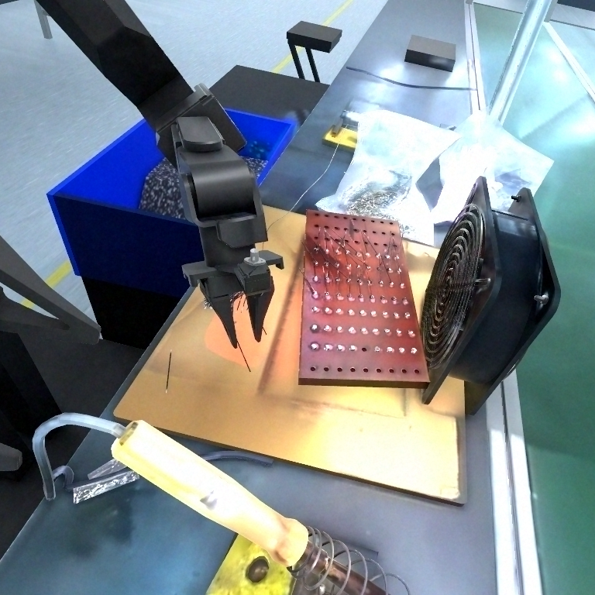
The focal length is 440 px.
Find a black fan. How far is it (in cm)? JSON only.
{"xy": [485, 269], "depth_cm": 42.1}
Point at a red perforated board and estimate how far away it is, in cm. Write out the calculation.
Position in the image: (369, 290)
Opposite edges: (302, 298), (413, 299)
Span in the image = sqrt((413 - 302)^2 + (299 - 298)^2) = 111 px
Physical span: about 14.9 cm
Depth = focal length * physical span / span in the image = 440 * 14.9 / 111 = 59.1 cm
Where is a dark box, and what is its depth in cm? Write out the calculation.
Position in the image: (426, 49)
Opposite edges: (407, 47), (455, 58)
Span in the image = sqrt((455 - 407)^2 + (58 - 47)^2) = 49 px
Physical span: about 17.2 cm
Depth = focal length * physical span / span in the image = 440 * 17.2 / 49 = 154.4 cm
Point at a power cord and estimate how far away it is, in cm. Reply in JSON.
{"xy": [77, 417], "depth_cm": 26.0}
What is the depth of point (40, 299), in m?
0.23
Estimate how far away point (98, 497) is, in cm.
40.6
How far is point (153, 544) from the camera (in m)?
0.39
